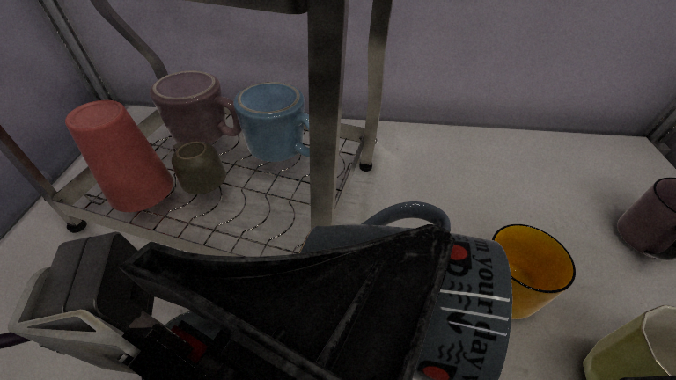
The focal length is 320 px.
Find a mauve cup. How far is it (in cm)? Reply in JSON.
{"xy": [184, 93], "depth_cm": 48.5}
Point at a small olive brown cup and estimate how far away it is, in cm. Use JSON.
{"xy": [198, 159], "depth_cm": 43.4}
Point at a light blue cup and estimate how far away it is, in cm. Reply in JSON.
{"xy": [283, 121], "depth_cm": 45.7}
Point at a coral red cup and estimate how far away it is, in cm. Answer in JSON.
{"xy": [120, 137], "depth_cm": 37.6}
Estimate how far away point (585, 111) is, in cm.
67.7
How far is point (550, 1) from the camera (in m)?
0.533
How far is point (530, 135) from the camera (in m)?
0.664
